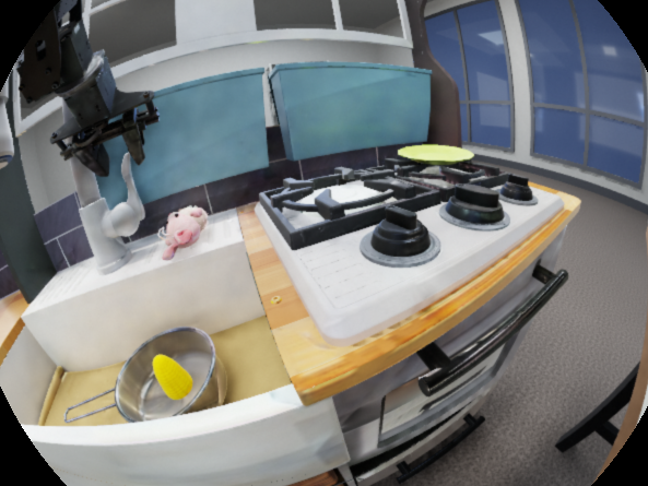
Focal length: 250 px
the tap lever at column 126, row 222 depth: 7.5 inches
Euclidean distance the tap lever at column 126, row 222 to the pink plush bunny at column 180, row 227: 2.6 inches
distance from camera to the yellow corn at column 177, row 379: 6.3 inches
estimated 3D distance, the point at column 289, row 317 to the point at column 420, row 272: 2.7 inches
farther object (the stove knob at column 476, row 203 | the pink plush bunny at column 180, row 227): the pink plush bunny
